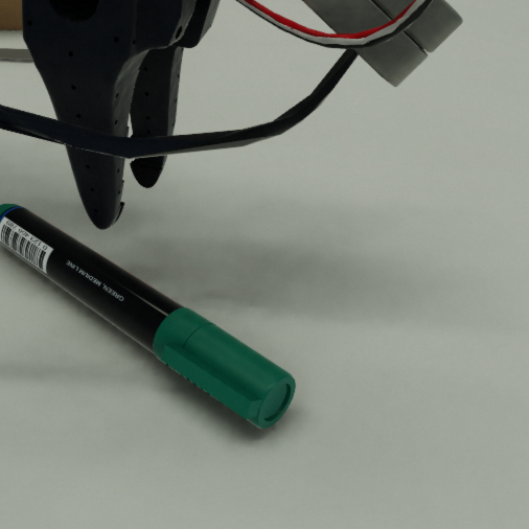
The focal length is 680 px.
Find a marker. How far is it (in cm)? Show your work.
Location: (129, 306)
Opposite edges: (67, 291), (93, 249)
Span in the image = √((93 − 67)² + (291 − 249)²) = 49 px
Real span ≈ 1.6 cm
Depth = focal length × real span ÷ span in the image = 680 × 1.6 ÷ 49 = 22.2 cm
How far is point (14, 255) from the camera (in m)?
0.256
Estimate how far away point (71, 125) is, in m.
0.158
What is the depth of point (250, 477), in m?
0.172
